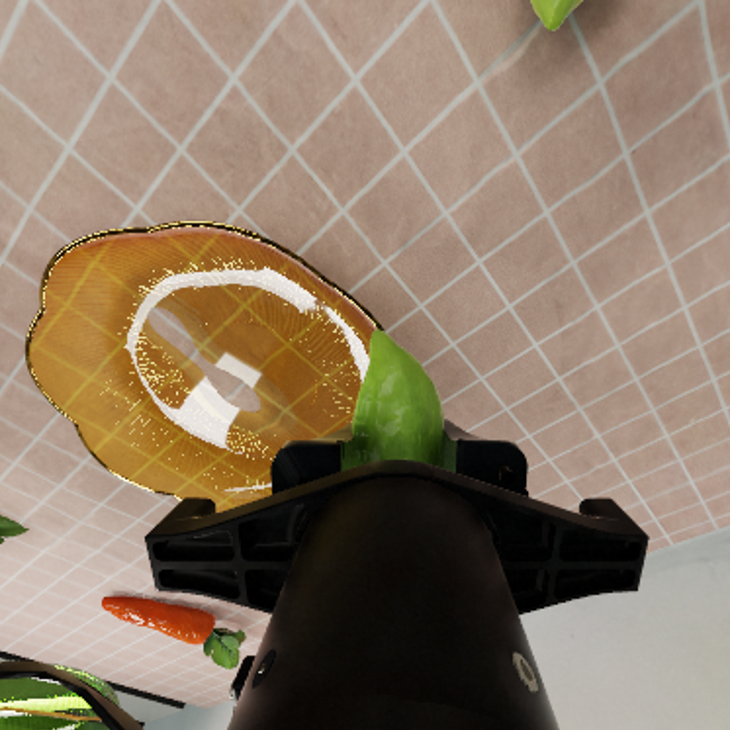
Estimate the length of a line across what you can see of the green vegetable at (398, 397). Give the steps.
Physical span ≈ 3.5 cm
Opposite edges: (358, 397), (440, 399)
Span in the image = √((440 − 358)² + (399 − 397)²) = 82 px
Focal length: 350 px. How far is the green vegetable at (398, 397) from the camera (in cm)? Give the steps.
Distance = focal length × physical span / span in the image = 350 × 3.5 / 82 = 14.9 cm
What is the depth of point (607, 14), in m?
0.163
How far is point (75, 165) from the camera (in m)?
0.197
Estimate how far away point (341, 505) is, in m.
0.089
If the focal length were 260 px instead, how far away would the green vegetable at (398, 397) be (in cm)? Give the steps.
Distance = focal length × physical span / span in the image = 260 × 3.5 / 82 = 11.1 cm
